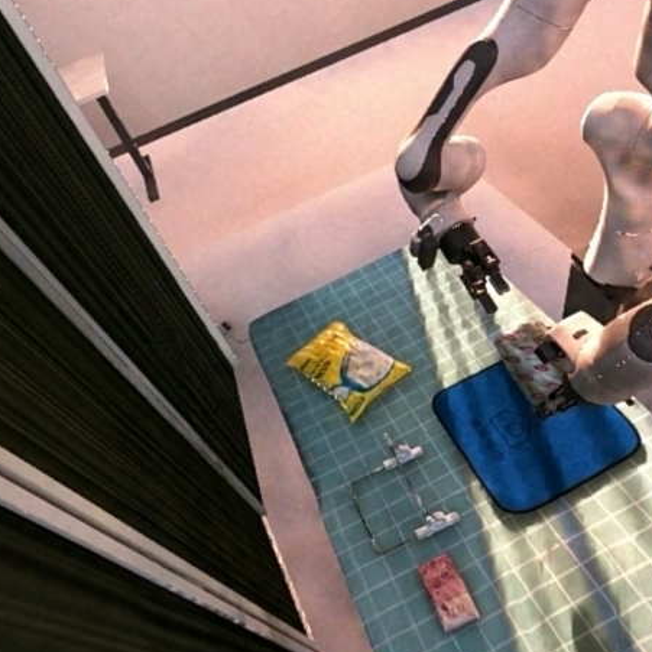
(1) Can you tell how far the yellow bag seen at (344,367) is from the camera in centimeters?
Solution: 109.9 cm
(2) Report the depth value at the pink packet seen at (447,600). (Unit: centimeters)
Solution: 79.1 cm
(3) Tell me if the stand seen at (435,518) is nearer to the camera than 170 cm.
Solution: Yes
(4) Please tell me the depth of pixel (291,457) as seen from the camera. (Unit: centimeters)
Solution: 180.5 cm
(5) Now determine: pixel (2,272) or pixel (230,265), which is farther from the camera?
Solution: Pixel (230,265)
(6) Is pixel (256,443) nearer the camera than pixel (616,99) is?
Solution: No
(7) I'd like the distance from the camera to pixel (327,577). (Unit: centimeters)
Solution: 151.1 cm
